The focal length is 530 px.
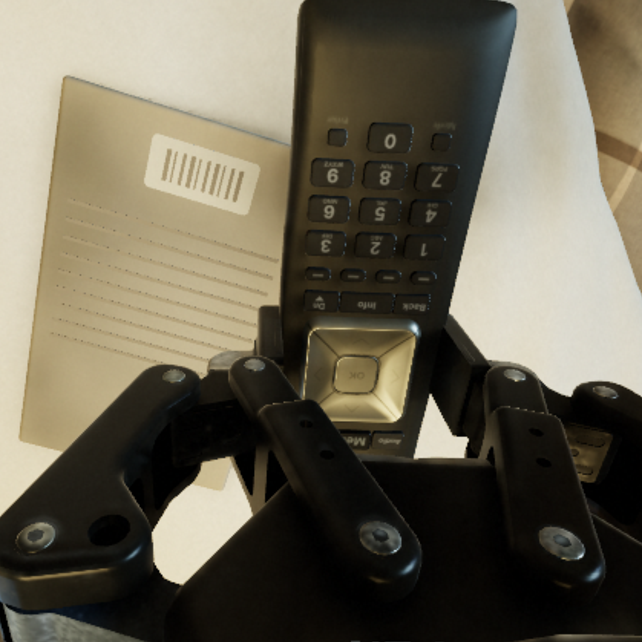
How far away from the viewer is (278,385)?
11.5cm

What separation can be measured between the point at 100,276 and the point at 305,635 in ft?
0.62

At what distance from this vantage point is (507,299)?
25.9 cm

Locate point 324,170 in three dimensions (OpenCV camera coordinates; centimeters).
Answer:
(0.0, -3.7, 13.4)

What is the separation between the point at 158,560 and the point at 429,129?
285mm

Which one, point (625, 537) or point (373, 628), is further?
point (625, 537)

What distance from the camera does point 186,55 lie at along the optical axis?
0.644ft

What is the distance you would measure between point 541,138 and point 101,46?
0.597ft

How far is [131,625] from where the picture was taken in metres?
0.07

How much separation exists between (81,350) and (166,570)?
0.16 meters

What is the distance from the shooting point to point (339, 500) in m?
0.08

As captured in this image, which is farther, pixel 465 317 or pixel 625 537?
pixel 465 317

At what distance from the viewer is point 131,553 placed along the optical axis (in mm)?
72

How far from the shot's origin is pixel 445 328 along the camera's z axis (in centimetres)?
15.8

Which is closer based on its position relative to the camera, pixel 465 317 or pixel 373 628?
pixel 373 628

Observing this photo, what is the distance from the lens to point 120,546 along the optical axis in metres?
0.07

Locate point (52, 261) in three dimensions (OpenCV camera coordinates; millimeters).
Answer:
(-114, -25, 215)
